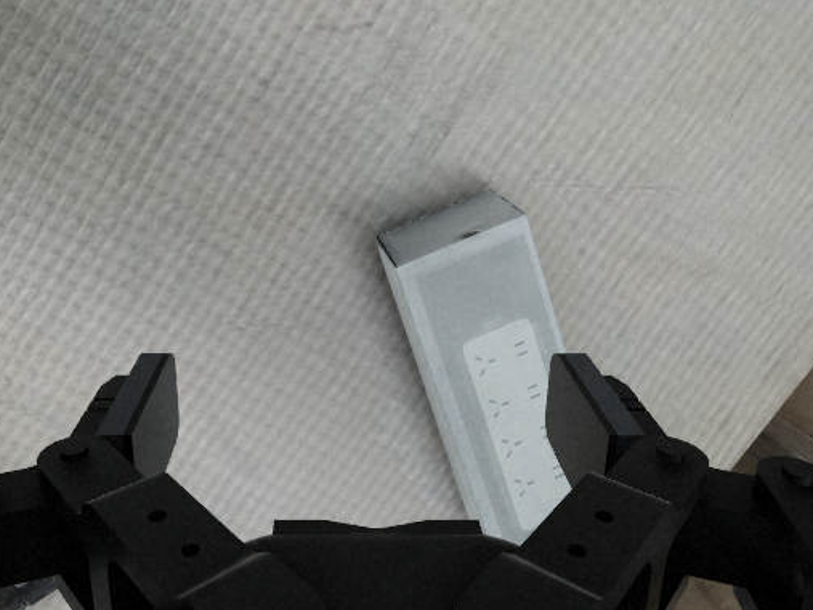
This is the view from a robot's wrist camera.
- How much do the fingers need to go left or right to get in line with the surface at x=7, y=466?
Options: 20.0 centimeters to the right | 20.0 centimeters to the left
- 20.0 centimeters to the left
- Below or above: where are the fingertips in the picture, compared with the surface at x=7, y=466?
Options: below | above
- above
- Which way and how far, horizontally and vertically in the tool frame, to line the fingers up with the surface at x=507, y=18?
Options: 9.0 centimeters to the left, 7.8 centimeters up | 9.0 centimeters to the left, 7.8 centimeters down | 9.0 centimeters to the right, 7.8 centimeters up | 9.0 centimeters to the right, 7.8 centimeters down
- 9.0 centimeters to the right, 7.8 centimeters up
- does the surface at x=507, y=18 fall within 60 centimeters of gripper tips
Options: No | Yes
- Yes
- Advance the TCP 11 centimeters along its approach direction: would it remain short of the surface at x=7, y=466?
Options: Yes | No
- Yes
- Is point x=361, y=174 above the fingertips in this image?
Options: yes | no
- yes
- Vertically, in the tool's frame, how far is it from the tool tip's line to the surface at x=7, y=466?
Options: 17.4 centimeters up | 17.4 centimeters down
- 17.4 centimeters down
